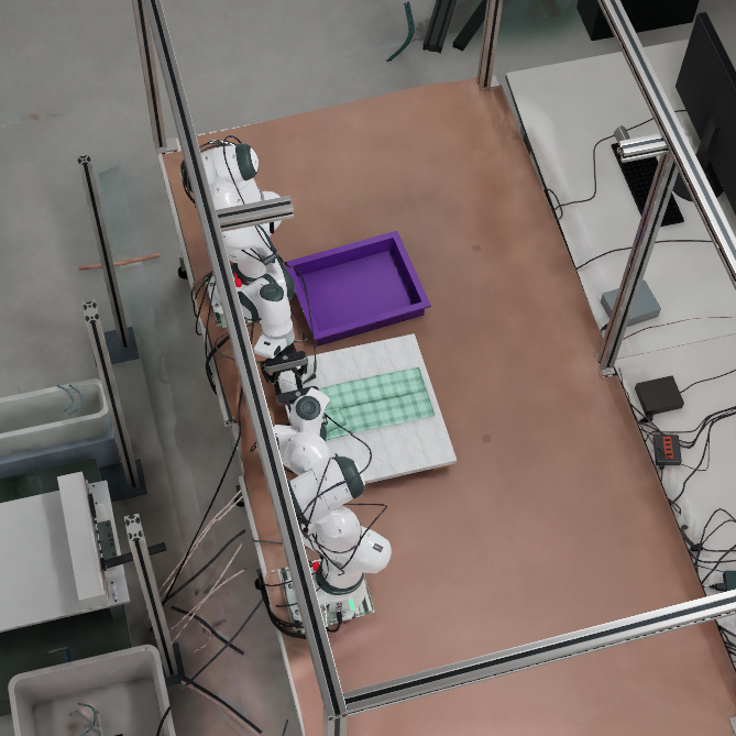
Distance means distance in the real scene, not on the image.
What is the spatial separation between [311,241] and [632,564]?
1.467m

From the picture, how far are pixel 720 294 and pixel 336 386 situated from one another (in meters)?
1.302

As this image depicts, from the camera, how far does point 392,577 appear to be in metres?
4.283

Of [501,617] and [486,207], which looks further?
[486,207]

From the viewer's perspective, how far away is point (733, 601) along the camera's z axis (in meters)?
3.043

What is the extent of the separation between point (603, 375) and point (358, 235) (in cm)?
92.1

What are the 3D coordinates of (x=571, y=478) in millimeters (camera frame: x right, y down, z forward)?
(606, 328, 4458)

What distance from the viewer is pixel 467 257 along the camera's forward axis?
4.850 metres

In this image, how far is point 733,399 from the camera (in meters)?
4.619

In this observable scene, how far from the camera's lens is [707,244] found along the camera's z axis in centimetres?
491.1

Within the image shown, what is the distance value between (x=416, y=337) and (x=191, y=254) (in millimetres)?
782

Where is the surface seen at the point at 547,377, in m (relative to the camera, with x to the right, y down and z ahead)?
(0.555, 0.031, 4.630)

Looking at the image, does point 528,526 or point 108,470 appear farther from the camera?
point 108,470

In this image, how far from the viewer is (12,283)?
564.2cm

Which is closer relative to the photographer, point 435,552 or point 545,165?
point 435,552

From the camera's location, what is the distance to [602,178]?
5.037 meters

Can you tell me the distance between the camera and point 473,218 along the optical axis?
493.0 cm
